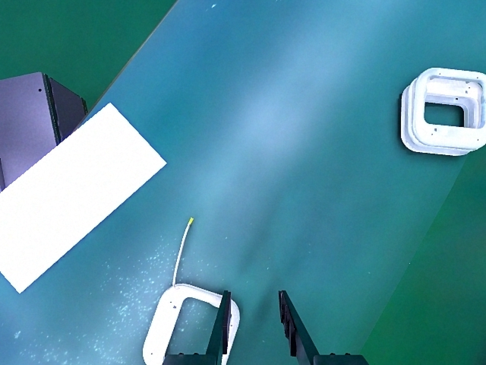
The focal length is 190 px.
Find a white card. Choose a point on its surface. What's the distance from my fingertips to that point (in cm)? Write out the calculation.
Where the fingertips would meet: pixel (254, 301), depth ≈ 17.8 cm
White card: pixel (77, 201), depth ≈ 21.5 cm
Forward = object depth - fingertip depth = 21.5 - 17.8 = 3.7 cm
Right of the fingertips ≈ -20.1 cm
Down from the fingertips ≈ -9.1 cm
Distance = √(forward² + right² + down²) = √(3.7² + (-20.1)² + (-9.1)²) = 22.4 cm
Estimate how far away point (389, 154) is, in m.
0.24
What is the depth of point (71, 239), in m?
0.21
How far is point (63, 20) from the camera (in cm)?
103.6
